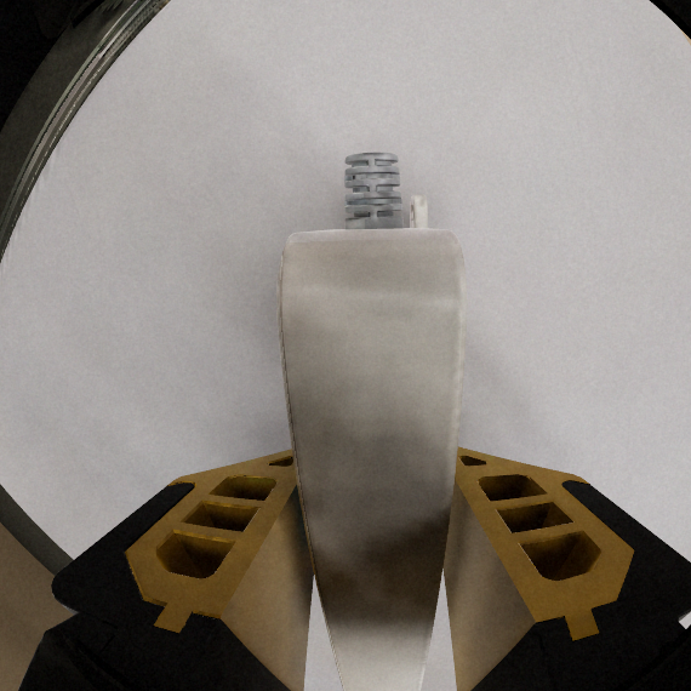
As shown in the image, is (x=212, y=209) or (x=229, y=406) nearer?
(x=212, y=209)

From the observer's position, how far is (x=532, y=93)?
95mm

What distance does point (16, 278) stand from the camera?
13.7 cm

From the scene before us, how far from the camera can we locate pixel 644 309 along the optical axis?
0.382ft

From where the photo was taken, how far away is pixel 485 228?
11.4cm

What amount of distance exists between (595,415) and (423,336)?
0.428 feet

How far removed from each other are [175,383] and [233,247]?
62 millimetres

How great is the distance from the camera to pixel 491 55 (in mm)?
92

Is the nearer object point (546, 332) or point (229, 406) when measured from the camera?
point (546, 332)

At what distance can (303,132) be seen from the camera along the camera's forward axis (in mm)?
108

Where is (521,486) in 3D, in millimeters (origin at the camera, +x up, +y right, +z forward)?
(-30, 36, 68)

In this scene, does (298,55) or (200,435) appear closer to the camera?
(298,55)

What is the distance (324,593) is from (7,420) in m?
0.235

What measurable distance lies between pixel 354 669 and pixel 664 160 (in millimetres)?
209

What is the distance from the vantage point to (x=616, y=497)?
15.0 cm

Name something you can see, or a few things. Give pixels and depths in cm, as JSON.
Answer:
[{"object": "white power strip", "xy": [355, 438], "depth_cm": 5.7}]

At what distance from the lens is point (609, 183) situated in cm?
10.2

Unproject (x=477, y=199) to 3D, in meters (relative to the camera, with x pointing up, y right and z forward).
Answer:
(0.048, 0.042, 0.111)
